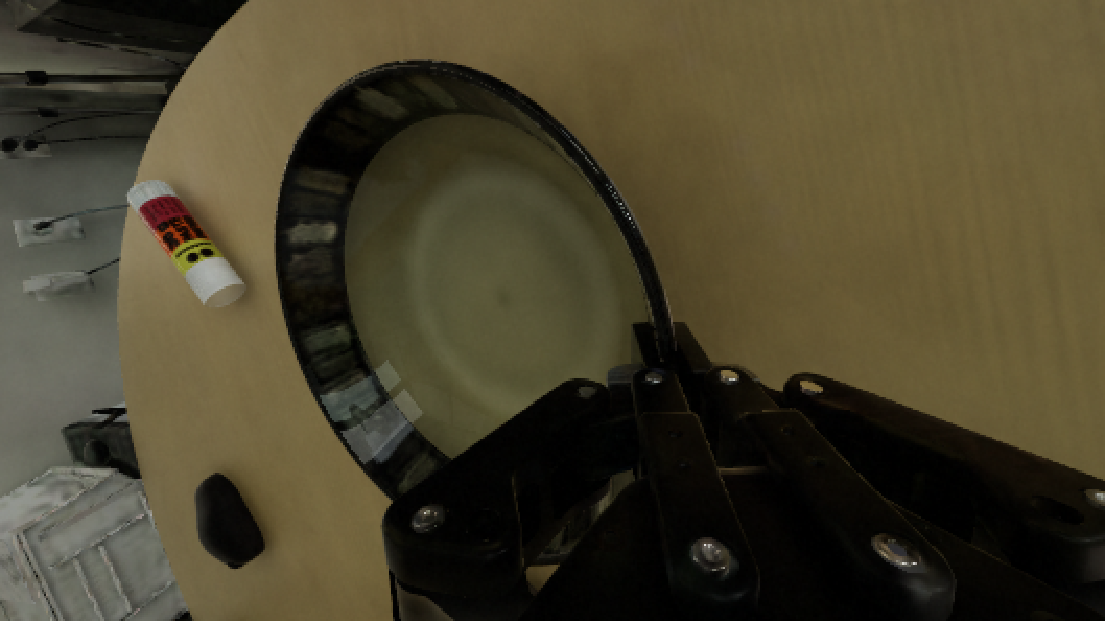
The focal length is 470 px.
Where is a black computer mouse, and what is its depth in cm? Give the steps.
Location: (220, 521)
Endpoints: (200, 483), (245, 564)
Size in pixels = sqrt((245 - 200)**2 + (564 - 483)**2) = 93 px
True size ~ 9.0 cm
Depth = focal length * true size / size in pixels = 470 * 9.0 / 93 = 45.5 cm
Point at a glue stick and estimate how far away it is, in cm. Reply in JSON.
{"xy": [170, 218], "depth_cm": 36.6}
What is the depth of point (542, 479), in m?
0.097
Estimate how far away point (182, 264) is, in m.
0.357
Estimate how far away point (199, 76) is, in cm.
34.1
